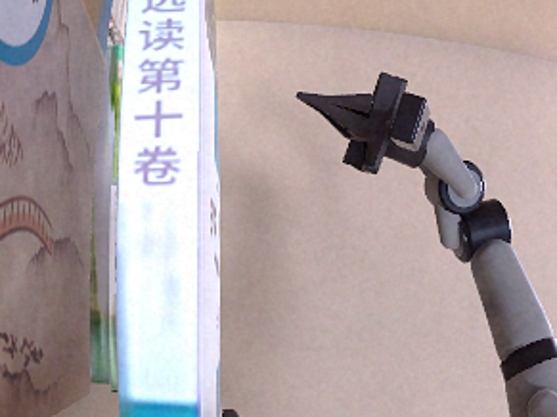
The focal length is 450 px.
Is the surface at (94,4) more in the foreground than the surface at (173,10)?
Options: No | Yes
No
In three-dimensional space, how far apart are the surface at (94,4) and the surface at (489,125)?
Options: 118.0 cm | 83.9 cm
118.0 cm
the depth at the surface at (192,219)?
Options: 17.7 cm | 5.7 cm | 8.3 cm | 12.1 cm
8.3 cm
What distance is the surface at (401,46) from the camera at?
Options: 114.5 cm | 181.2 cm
114.5 cm
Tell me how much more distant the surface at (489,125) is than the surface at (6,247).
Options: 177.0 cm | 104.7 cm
104.7 cm
